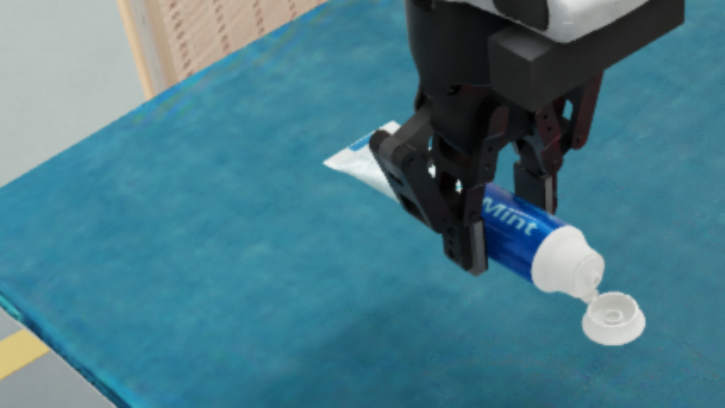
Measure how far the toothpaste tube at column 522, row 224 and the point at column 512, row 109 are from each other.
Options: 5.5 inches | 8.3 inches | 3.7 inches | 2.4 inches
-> 2.4 inches
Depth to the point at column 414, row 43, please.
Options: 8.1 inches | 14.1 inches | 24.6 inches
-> 24.6 inches
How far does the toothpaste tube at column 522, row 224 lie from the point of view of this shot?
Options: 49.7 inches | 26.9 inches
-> 26.9 inches
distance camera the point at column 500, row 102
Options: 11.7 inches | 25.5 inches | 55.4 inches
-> 25.5 inches
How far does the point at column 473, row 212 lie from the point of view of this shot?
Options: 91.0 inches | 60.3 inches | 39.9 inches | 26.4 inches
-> 26.4 inches
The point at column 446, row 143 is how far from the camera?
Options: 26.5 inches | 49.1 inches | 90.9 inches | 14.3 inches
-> 26.5 inches
